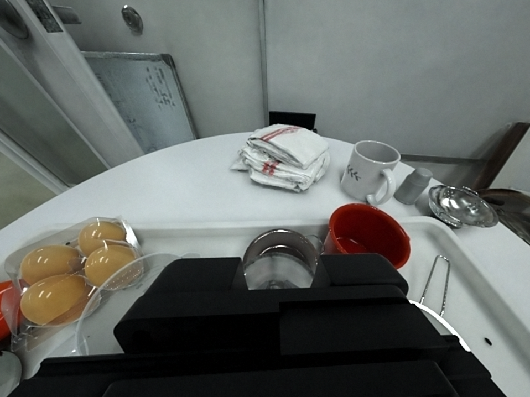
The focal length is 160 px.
<question>In which direction and by how much should the end effector translate sideways to align with the white towels at (249, 160)? A rough figure will do.</question>
<answer>The lateral offset of the white towels at (249, 160) from the gripper fingertips is 5 cm left.</answer>
<question>Pick whichever of the egg carton at (43, 310) and the grey shaker at (407, 195) is closer to the fingertips.</question>
<answer>In the comparison of the egg carton at (43, 310) and the grey shaker at (407, 195), the gripper's nearest is the egg carton.</answer>
<question>Forward gap along the gripper's axis between gripper tips and the white mug at (375, 171)? A rough figure will do.</question>
<answer>In the gripper's forward direction, the gap from the tips to the white mug at (375, 171) measures 17 cm.</answer>
<question>Question for the scene: gripper goes 39 cm ahead in its facing direction — is the white towels at (249, 160) still beyond it?</question>
<answer>No</answer>
<question>Along the gripper's pointing direction, would the towel at (306, 142) lie beyond a 10 cm advance?</question>
<answer>Yes</answer>
<question>To point the jaws dead-on at the white mug at (375, 171), how much should they move horizontally and vertically in the gripper frame? A rough figure will do.</question>
<answer>For a straight-on approach to the white mug at (375, 171), shift the end effector 18 cm right and 6 cm up.</answer>
